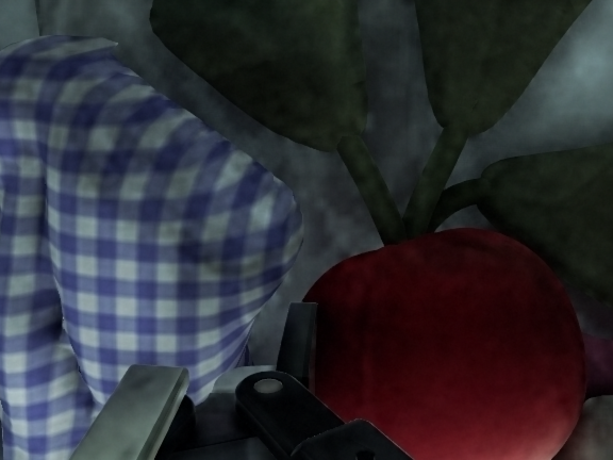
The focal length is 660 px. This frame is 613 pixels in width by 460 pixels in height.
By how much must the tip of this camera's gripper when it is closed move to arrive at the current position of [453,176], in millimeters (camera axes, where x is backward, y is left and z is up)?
(-35, -5, 42)

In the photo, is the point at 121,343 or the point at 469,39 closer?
the point at 121,343

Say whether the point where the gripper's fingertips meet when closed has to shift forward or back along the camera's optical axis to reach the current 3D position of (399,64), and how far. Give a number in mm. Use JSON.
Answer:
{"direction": "forward", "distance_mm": 27}

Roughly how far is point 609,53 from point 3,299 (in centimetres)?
17.5

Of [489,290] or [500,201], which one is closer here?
[489,290]

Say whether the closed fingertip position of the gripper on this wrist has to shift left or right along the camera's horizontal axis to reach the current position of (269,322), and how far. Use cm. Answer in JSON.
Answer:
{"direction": "left", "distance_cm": 5.3}

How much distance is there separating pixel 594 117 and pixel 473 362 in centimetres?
10.0

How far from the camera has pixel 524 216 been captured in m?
0.184

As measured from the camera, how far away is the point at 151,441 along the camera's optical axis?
0.097m

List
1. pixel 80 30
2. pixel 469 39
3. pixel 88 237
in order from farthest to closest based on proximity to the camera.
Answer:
1. pixel 80 30
2. pixel 469 39
3. pixel 88 237

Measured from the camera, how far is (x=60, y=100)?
0.137 meters

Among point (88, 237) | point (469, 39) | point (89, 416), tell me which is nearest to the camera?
point (88, 237)

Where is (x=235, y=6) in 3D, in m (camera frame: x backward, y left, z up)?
(-0.170, 0.018, 0.057)

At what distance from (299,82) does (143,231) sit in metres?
0.061

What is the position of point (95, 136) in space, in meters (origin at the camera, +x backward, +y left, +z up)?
(-0.135, 0.042, 0.019)

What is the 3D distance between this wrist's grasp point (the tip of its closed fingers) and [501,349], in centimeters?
2.9

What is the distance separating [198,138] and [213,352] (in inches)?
2.00

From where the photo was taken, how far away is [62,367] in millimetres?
150

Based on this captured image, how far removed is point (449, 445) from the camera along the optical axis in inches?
5.55

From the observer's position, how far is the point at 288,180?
208 millimetres

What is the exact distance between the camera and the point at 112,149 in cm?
13.6

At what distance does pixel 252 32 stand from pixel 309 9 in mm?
16

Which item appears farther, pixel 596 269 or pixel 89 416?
pixel 596 269

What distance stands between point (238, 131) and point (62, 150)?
0.257 ft

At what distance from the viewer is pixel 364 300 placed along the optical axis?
0.495 ft

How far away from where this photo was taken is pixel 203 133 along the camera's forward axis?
0.539 ft

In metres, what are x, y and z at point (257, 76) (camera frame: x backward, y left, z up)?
(-0.170, 0.013, 0.040)
